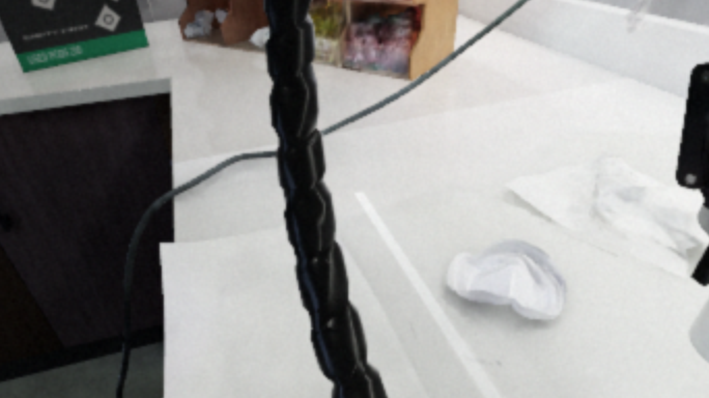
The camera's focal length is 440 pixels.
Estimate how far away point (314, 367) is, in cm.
33.2
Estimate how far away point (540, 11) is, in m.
0.903
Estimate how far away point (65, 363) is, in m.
1.388
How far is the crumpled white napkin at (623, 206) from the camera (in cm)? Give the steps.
Actual span ≈ 16.8 cm
Edges: (551, 171), (701, 244)
Span in the image = √((701 − 551)² + (244 − 171)²) = 167 px
Depth = focal length × actual span / span in the image = 440 × 16.8 / 167 = 44.3 cm
